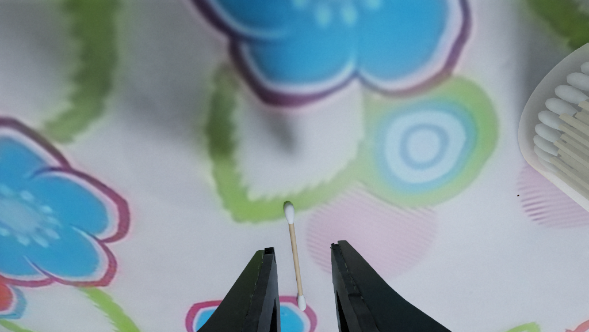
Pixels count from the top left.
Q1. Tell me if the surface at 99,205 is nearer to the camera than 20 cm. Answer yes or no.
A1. Yes

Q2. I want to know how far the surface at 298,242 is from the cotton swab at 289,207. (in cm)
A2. 2.1 cm

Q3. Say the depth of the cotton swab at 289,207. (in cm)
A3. 12.5 cm

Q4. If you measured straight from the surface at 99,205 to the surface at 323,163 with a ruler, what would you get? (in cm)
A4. 8.6 cm

